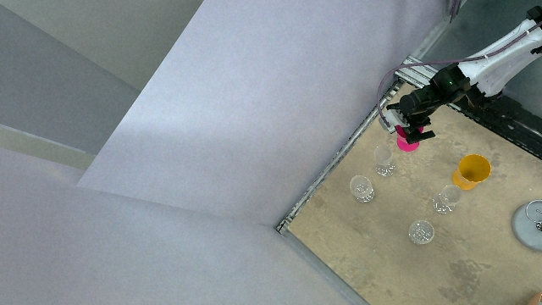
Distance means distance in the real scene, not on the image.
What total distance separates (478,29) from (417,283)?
3.017ft

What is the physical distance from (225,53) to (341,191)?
32.30 inches

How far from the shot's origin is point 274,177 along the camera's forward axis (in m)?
1.094

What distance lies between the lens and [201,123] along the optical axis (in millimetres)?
680

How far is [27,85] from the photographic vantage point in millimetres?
822

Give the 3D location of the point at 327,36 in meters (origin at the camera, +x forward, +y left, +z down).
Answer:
(0.879, -0.138, -0.284)

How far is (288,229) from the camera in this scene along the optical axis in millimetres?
1338

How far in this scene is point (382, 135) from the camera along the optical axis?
1.312 meters

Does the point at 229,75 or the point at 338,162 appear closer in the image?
the point at 229,75

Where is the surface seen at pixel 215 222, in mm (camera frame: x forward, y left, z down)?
(878, 136, 171)

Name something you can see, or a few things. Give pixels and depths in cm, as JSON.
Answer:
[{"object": "clear wine glass", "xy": [362, 193], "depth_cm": 111.4}]

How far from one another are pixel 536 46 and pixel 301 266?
860 millimetres

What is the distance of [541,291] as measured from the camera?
1.049m

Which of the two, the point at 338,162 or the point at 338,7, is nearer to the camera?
the point at 338,7

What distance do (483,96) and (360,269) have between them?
0.675 m

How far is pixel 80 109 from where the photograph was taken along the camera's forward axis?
95.6 cm

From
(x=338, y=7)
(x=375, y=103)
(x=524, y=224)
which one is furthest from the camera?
(x=375, y=103)

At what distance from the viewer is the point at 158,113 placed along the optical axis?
0.581 metres
